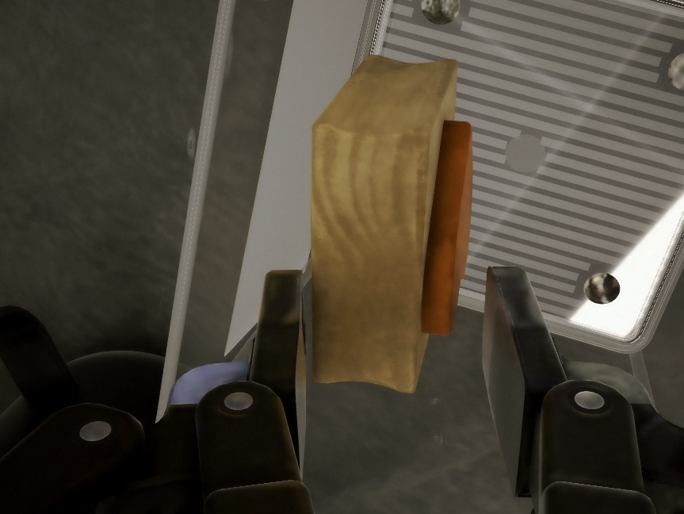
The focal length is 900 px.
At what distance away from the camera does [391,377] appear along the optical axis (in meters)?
0.165

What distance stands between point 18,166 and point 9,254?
0.093ft

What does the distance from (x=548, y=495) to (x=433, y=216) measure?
69mm

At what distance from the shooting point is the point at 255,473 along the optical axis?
109 mm

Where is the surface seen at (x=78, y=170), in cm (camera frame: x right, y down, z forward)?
(-6.6, -2.2, 22.6)

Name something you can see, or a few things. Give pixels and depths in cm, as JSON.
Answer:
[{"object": "wooden block", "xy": [417, 188], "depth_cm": 14.8}]

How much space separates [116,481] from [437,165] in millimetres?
81

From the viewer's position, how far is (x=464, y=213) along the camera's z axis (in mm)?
173

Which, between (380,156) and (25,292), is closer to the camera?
(380,156)

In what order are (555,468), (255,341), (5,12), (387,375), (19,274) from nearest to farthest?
(555,468) → (255,341) → (387,375) → (5,12) → (19,274)

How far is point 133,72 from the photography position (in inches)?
8.26

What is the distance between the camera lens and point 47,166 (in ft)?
0.746

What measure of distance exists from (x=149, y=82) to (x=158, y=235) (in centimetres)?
4.1

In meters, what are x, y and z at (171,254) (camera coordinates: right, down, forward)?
(-0.044, -0.001, 0.231)

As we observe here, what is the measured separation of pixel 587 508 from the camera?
98 mm

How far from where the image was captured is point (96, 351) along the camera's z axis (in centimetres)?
25.1

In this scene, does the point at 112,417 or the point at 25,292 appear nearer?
the point at 112,417

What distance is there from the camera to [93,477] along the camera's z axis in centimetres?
11.1
